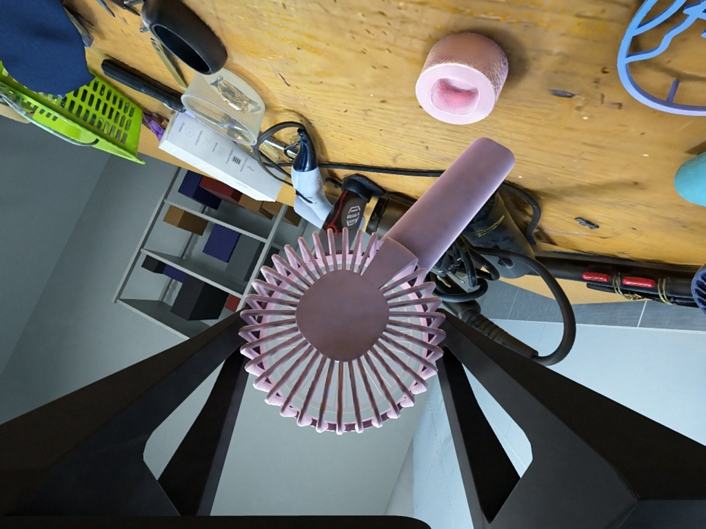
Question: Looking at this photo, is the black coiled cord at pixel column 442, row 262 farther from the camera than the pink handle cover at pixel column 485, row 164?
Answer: Yes

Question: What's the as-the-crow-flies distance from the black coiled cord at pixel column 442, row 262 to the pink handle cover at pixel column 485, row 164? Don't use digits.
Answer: One hundred twenty-two millimetres

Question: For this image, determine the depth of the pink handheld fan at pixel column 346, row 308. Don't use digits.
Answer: Ninety-one millimetres

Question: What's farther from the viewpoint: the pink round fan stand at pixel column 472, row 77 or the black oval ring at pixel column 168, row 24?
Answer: The black oval ring

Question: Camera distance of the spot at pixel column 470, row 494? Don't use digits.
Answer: Eighty-four millimetres

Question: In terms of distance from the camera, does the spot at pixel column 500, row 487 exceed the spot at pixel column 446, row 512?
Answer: No

